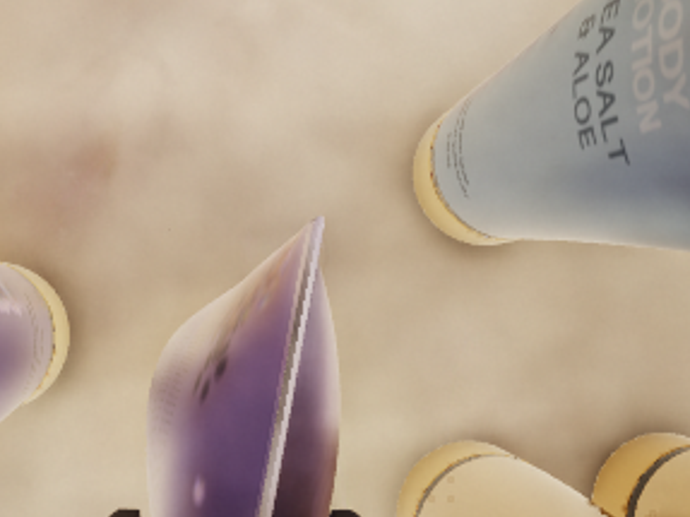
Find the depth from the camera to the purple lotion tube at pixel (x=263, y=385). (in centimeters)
~10.4 centimeters
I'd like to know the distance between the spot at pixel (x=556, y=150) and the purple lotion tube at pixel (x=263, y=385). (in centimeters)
~11.0 centimeters
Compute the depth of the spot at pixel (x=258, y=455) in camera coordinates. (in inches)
~4.0 inches
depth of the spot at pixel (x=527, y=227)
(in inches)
~9.1 inches
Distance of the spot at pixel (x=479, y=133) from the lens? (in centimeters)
~23.2 centimeters
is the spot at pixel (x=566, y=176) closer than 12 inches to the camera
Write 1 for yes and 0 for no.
1
